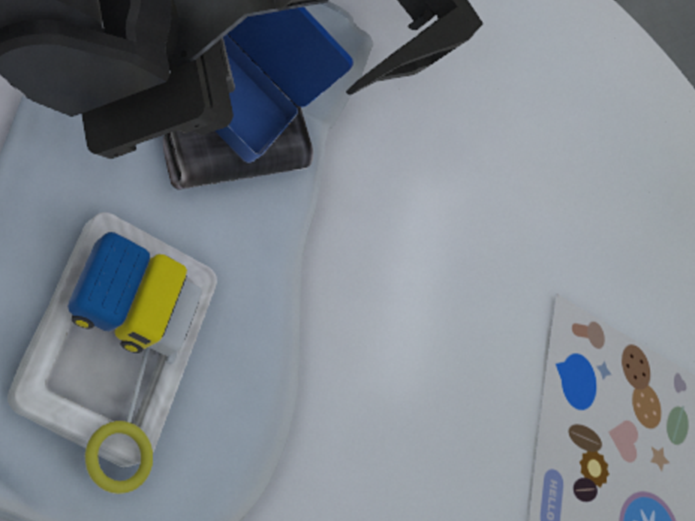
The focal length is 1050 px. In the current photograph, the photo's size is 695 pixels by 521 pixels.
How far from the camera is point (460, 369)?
2.284 feet

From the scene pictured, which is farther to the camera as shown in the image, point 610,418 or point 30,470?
point 610,418

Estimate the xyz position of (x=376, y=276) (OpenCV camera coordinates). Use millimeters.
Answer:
(18, 10, 679)

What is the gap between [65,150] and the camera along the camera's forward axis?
55.6cm

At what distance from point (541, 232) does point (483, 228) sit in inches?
2.20

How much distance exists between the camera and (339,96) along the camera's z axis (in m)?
0.682

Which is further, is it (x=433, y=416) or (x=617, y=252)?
(x=617, y=252)

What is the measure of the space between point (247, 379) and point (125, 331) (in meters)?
0.098

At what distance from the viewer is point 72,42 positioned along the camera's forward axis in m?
0.406

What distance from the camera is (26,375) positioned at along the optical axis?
50.1cm

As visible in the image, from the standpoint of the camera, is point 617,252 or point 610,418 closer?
point 610,418

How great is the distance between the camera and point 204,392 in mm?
575

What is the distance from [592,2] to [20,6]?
613mm

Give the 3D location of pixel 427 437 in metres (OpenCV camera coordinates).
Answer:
(0.050, 0.110, 0.666)

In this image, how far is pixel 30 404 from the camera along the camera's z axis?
499 millimetres

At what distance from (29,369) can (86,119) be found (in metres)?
0.124

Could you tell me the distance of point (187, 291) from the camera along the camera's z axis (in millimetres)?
539

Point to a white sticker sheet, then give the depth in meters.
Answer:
(626, 437), 0.760 meters
